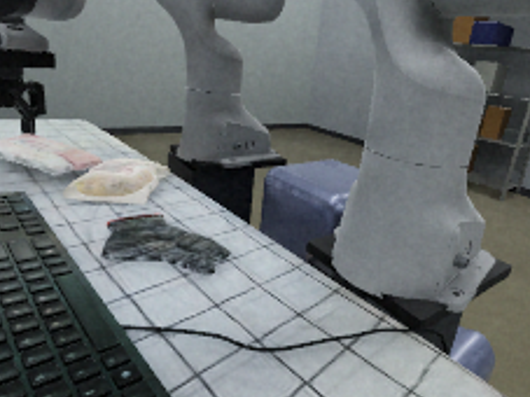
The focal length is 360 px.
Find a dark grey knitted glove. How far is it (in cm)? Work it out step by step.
Pixel: (136, 246)
Edge pixels: (110, 233), (231, 252)
Apparent size = √((231 - 110)² + (252 - 233)²) = 122 px
True size ≈ 14.4 cm
Depth = focal length · true size / apparent size = 360 · 14.4 / 122 = 42.5 cm
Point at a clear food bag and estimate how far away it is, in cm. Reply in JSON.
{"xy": [129, 176], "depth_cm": 52.7}
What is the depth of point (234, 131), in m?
0.73
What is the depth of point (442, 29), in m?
0.37
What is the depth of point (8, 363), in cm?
22.7
